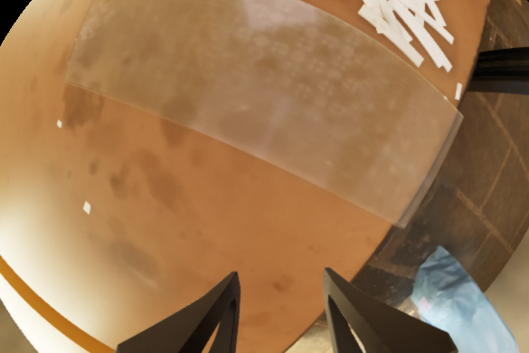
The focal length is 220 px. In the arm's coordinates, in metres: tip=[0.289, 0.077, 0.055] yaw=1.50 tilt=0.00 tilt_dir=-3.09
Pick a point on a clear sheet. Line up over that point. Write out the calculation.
Clear sheet: at (239, 71)
Where the gripper would land: (278, 193)
Offset right in the image ≈ -0.032 m
Offset up in the image ≈ 0.127 m
Image right, in the arm's axes = (cos(yaw), sin(yaw)) = (cos(1.50), sin(1.50)) = (0.071, 0.997)
Image up, in the arm's axes = (-sin(yaw), cos(yaw)) = (-0.997, 0.071)
Move = offset right × image right + offset up × image up = -0.032 × (0.071, 0.997) + 0.127 × (-0.997, 0.071) = (-0.129, -0.023) m
New position = tip + move = (0.289, 0.077) + (-0.129, -0.023) = (0.160, 0.054) m
Distance to move = √((-0.129)² + (-0.023)²) = 0.131 m
Lined up already (within 0.02 m)? 0.131 ≥ 0.02, so no
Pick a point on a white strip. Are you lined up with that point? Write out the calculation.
White strip: at (448, 36)
Where the gripper would land: (278, 193)
Offset right in the image ≈ 0.212 m
Offset up in the image ≈ 0.197 m
Image right, in the arm's axes = (cos(yaw), sin(yaw)) = (cos(1.50), sin(1.50)) = (0.071, 0.997)
Image up, in the arm's axes = (-sin(yaw), cos(yaw)) = (-0.997, 0.071)
Move = offset right × image right + offset up × image up = 0.212 × (0.071, 0.997) + 0.197 × (-0.997, 0.071) = (-0.181, 0.225) m
New position = tip + move = (0.289, 0.077) + (-0.181, 0.225) = (0.108, 0.302) m
Distance to move = √((-0.181)² + 0.225²) = 0.289 m
Lined up (within 0.02 m)? 0.289 ≥ 0.02, so no
